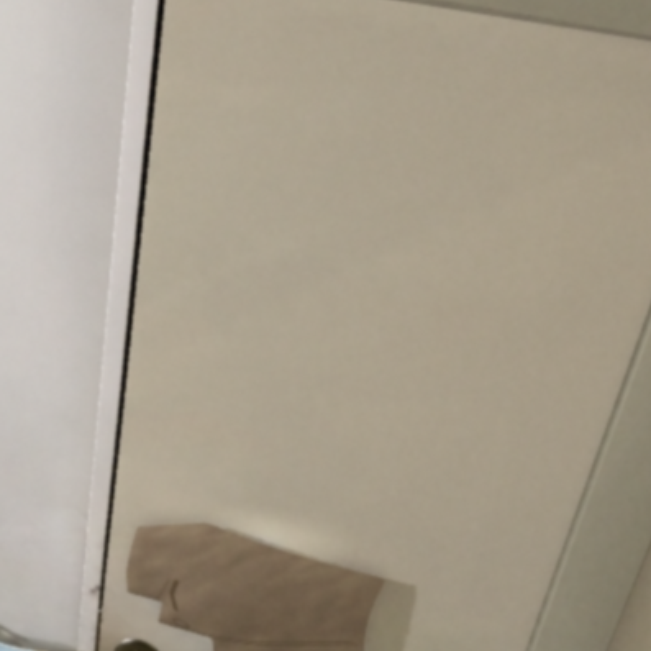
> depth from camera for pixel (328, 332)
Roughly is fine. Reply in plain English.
Looks like 144 cm.
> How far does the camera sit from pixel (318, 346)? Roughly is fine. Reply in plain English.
I'd estimate 145 cm.
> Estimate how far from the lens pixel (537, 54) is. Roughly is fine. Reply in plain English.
Close to 126 cm.
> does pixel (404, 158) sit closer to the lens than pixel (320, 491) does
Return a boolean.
true
